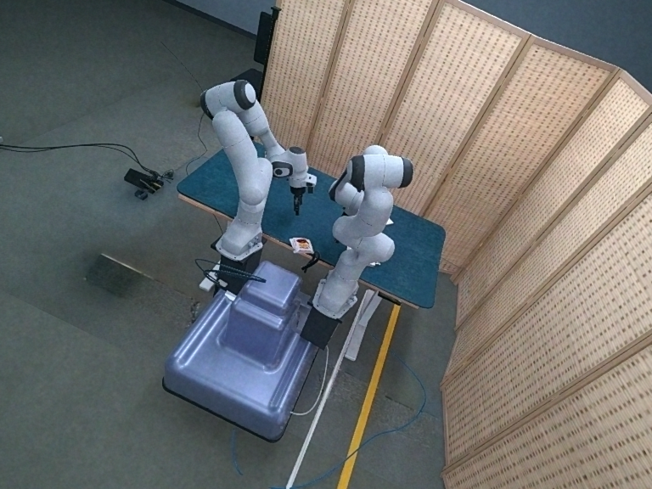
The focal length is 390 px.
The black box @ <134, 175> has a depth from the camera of 3.0 m.
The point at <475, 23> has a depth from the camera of 2.1 m.
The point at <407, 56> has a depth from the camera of 2.4 m.
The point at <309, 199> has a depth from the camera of 2.2 m.
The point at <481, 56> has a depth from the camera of 2.2 m.
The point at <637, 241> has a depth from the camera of 1.4 m.
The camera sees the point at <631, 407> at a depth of 1.2 m.
